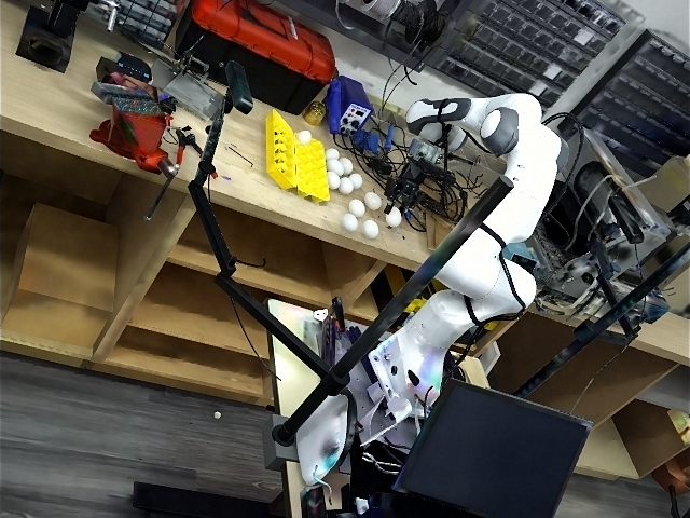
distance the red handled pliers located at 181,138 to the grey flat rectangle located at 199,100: 20 cm.
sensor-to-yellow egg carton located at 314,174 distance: 223 cm.
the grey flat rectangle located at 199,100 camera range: 215 cm.
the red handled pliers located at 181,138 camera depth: 199 cm.
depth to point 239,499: 236 cm.
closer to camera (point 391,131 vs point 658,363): Point 391,131.
